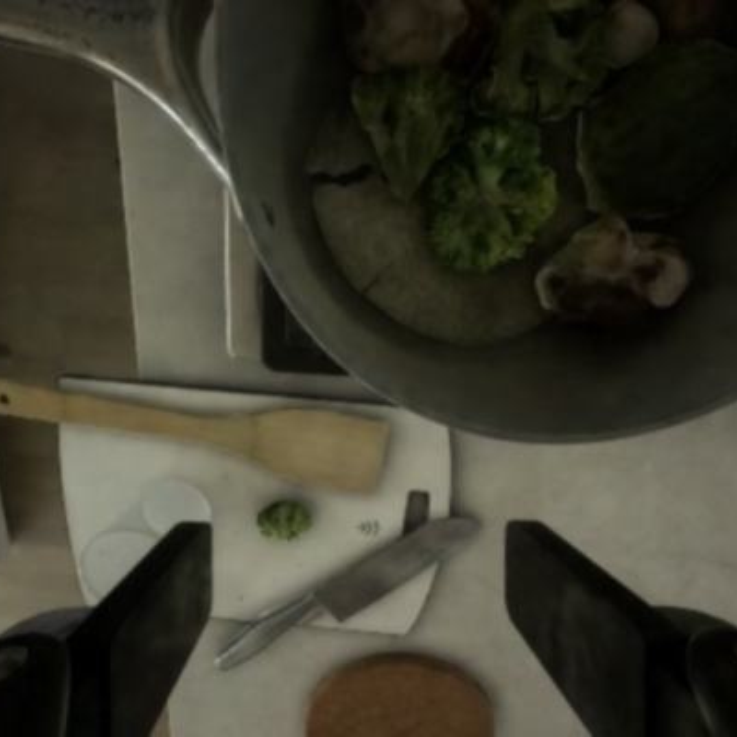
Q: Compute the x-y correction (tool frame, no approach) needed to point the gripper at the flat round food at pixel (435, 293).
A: 50 mm to the right, 79 mm up
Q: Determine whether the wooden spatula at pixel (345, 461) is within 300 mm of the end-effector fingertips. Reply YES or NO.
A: YES
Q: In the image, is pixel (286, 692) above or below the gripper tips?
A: below
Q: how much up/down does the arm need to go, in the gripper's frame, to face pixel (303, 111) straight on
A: 162 mm up
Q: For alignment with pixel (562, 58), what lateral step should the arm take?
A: 83 mm to the right
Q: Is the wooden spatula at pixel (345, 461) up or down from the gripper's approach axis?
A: down
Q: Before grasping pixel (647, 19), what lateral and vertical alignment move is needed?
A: 111 mm to the right, 170 mm up
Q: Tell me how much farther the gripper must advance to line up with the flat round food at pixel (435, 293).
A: 116 mm
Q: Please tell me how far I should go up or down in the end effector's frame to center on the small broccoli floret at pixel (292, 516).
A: 75 mm down
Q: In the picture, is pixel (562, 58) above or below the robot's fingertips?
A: above
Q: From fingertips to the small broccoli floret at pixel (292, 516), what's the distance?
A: 212 mm
